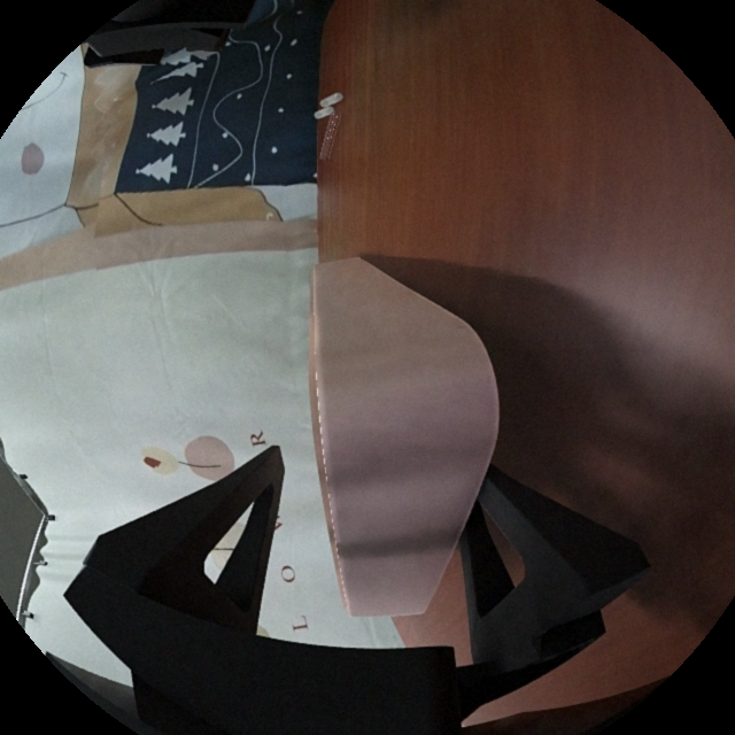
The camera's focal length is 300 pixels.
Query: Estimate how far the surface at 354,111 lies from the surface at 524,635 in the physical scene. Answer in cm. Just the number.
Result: 36.5
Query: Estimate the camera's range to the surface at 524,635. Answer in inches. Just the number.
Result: 1.6
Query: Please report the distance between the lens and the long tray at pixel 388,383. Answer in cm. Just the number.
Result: 6.8
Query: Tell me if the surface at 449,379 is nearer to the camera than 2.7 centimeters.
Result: nope
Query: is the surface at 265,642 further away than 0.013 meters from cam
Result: yep
